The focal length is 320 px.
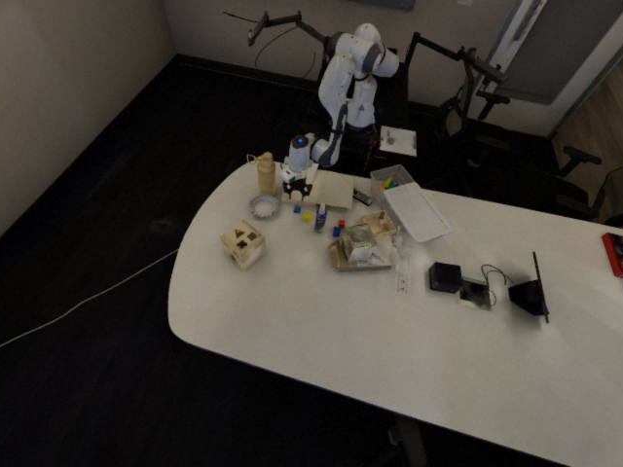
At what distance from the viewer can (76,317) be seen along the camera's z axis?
78.82 inches

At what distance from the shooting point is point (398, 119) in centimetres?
195.9

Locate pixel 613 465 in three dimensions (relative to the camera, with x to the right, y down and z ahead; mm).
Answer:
(1052, 809, 1165)

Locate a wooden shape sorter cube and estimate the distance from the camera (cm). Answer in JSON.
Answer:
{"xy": [248, 233], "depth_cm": 142.4}

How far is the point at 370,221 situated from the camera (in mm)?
1682

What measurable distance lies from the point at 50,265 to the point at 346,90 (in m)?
2.277

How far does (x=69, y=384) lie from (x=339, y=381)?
159.9 cm

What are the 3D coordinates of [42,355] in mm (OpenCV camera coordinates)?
(-1584, 718, 1862)

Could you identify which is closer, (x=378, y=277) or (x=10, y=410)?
(x=378, y=277)

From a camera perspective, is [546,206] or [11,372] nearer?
[11,372]

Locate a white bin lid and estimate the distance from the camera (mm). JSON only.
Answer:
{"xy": [419, 214], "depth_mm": 1588}

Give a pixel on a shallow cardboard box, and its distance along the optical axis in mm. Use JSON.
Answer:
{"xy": [368, 264], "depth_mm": 1483}

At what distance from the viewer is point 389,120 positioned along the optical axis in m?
1.946

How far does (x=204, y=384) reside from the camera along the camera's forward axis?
1.857 metres

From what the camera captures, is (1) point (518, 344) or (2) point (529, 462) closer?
(1) point (518, 344)

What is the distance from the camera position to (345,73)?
1219mm

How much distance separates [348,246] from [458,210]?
2.456ft

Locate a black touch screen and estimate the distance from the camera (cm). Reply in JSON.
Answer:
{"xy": [533, 297], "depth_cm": 143.2}

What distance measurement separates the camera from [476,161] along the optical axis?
2.438 metres

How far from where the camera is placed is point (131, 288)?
7.030 feet

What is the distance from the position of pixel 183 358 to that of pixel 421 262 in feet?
4.836
